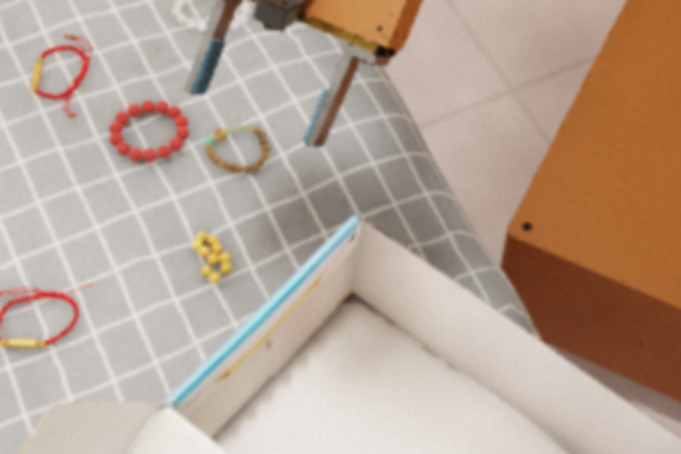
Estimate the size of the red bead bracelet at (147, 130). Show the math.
Actual size ≈ 7.7 cm
Opposite edges: (109, 130), (189, 130)
Size in the image = 189 - 109 = 80 px
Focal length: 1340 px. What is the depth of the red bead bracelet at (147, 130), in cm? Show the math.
Depth = focal length · actual size / size in the image = 1340 · 7.7 / 80 = 129.0 cm
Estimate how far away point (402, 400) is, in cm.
115.3
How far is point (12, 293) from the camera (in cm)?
117.6
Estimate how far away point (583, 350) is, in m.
1.697
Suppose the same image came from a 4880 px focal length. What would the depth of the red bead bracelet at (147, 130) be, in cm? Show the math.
Depth = focal length · actual size / size in the image = 4880 · 7.7 / 80 = 469.7 cm
